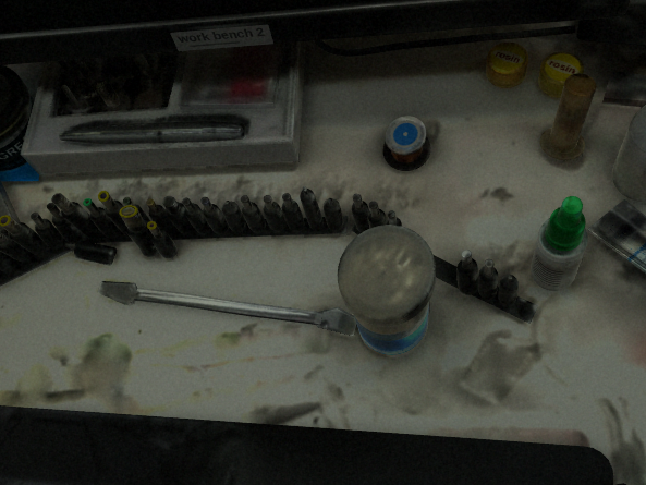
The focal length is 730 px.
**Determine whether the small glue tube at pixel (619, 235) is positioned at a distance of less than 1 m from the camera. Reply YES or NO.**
YES

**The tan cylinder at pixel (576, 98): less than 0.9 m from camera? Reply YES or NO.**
YES

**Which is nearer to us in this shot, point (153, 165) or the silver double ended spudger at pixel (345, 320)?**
the silver double ended spudger at pixel (345, 320)

